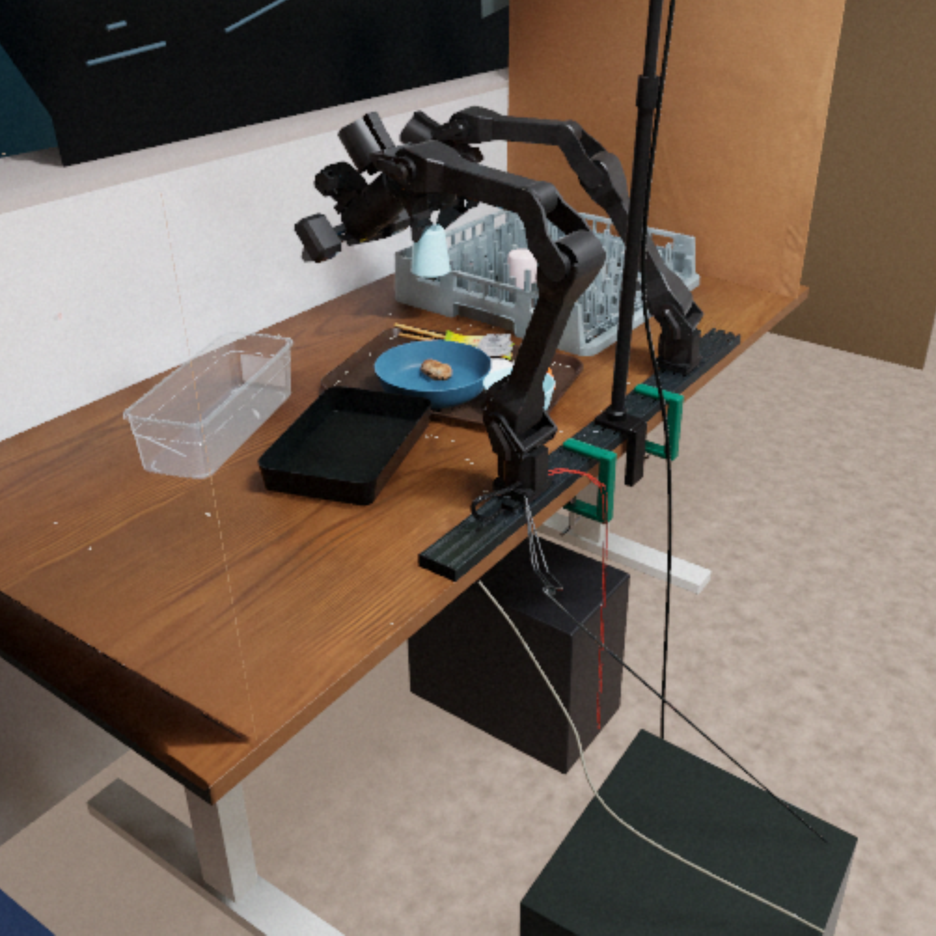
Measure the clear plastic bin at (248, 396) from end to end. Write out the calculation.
Actual size: about 31.7 cm
Endpoints: (141, 464), (292, 343)
Apparent size = sqrt((292 - 141)^2 + (464 - 343)^2) = 193 px
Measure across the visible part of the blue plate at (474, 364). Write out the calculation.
Actual size: about 19.5 cm
Endpoints: (377, 373), (489, 373)
Apparent size = 489 - 377 = 112 px
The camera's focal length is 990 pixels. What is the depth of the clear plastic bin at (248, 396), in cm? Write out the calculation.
Depth = focal length * actual size / apparent size = 990 * 31.7 / 193 = 162.6 cm
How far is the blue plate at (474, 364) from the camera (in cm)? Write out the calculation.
Depth = focal length * actual size / apparent size = 990 * 19.5 / 112 = 172.4 cm
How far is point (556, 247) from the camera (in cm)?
118.0
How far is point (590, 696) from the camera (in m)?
1.929
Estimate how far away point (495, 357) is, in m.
1.852
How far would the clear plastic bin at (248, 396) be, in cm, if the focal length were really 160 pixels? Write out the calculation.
Depth = focal length * actual size / apparent size = 160 * 31.7 / 193 = 26.3 cm
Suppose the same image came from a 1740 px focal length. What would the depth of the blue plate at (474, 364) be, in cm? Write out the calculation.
Depth = focal length * actual size / apparent size = 1740 * 19.5 / 112 = 302.9 cm
